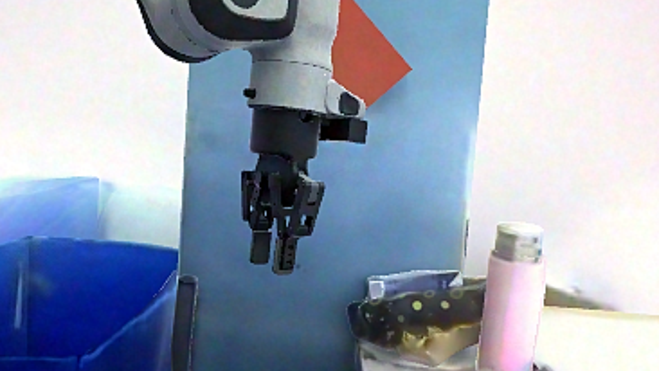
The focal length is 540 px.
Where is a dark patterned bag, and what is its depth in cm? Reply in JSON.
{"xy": [420, 321], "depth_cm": 76.6}
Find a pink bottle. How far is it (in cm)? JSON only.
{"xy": [519, 285], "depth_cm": 72.2}
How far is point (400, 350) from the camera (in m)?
0.766
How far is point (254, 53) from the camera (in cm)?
57.0
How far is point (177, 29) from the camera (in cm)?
54.5
